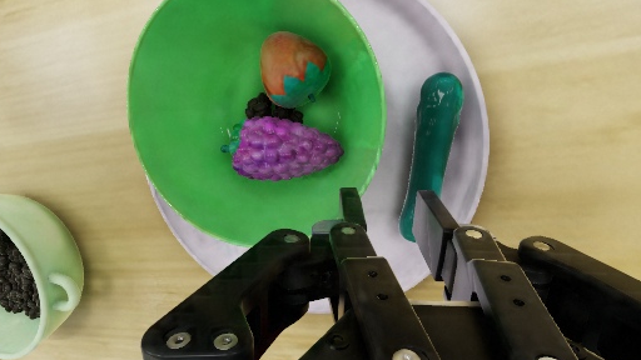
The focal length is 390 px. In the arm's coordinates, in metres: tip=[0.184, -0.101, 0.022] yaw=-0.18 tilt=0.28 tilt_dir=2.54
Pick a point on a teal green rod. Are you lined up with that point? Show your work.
Teal green rod: at (428, 163)
Where the gripper would land: (397, 160)
Error right in the image ≈ 0.019 m
Error up in the image ≈ 0.005 m
Image right, in the arm's axes = (cos(yaw), sin(yaw)) = (cos(-0.18), sin(-0.18)) = (0.984, -0.179)
Image up, in the arm's axes = (-sin(yaw), cos(yaw)) = (0.179, 0.984)
Move = error right × image right + error up × image up = 0.019 × (0.984, -0.179) + 0.005 × (0.179, 0.984) = (0.020, 0.002) m
Target = tip + move = (0.184, -0.101) + (0.020, 0.002) = (0.204, -0.099) m
Length of the move = √(0.020² + 0.002²) = 0.02010 m
Lined up (within 0.02 m)? 0.02010 ≥ 0.02, so no
